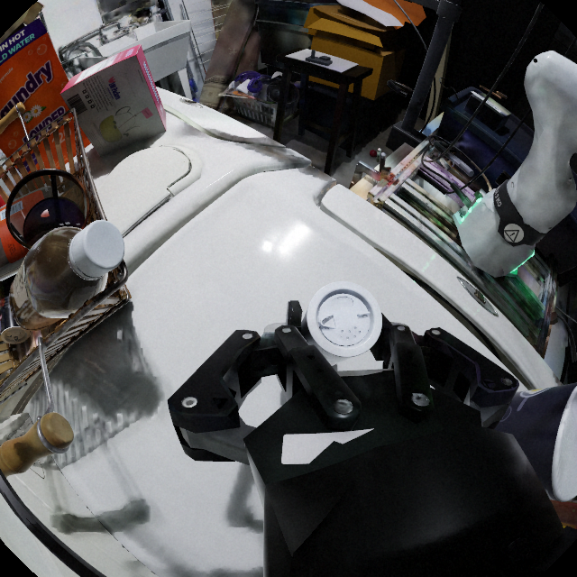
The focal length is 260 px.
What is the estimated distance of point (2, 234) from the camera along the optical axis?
0.498 ft

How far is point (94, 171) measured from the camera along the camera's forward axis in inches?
11.88

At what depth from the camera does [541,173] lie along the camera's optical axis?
8.56 inches

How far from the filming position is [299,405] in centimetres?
8.2

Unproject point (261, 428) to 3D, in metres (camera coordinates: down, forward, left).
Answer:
(0.043, 0.072, 0.008)

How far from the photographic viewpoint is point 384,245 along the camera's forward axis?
0.953 feet

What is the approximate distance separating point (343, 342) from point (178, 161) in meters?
0.306

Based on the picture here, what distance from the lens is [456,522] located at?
0.069 ft

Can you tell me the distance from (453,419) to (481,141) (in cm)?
68.5

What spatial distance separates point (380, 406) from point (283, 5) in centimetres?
205.4

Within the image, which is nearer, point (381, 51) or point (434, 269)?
point (434, 269)

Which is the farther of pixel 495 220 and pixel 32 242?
pixel 495 220

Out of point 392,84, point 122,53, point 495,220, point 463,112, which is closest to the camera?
point 122,53

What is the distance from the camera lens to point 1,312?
0.164 metres

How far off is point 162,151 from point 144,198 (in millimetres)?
88

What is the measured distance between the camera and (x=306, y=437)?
6.6cm

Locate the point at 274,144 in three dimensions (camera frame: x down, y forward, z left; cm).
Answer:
(-25.0, 41.1, 2.4)
